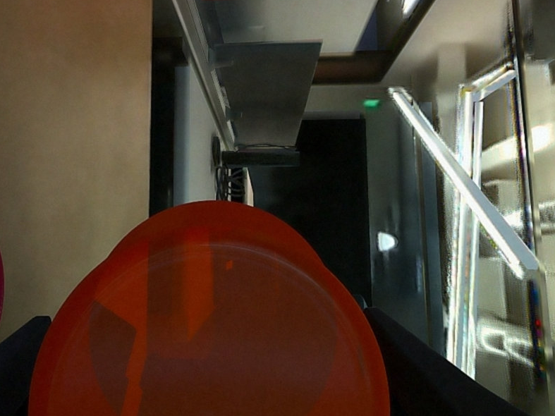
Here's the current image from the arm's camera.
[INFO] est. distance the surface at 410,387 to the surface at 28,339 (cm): 6.6
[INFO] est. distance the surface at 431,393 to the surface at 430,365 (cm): 0.6
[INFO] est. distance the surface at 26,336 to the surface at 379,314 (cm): 6.7
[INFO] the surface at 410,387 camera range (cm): 8.8
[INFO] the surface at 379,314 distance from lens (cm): 10.7
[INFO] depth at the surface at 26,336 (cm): 9.3
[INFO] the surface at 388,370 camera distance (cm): 9.7
